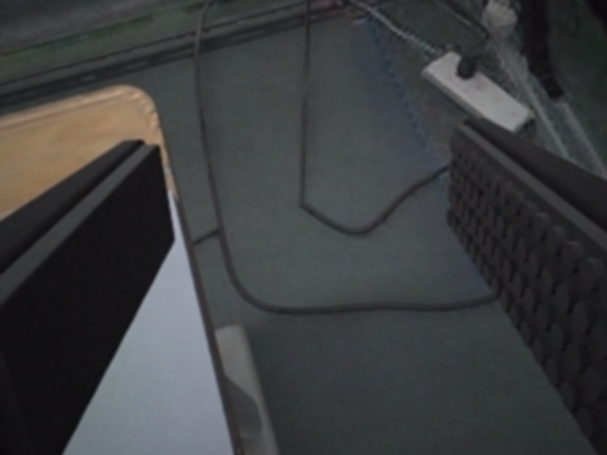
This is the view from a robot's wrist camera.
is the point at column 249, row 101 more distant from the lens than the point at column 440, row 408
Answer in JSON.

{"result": true}

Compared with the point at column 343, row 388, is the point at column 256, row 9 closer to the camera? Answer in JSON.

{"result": false}

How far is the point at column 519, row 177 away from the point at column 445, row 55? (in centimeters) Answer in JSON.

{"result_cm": 107.8}

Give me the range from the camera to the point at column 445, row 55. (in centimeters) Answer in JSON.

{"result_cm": 107.3}

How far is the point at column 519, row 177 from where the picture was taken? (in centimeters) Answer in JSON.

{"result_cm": 7.3}

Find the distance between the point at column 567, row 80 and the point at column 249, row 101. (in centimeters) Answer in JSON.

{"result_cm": 61.5}

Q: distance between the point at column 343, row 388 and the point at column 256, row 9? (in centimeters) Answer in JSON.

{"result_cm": 75.5}

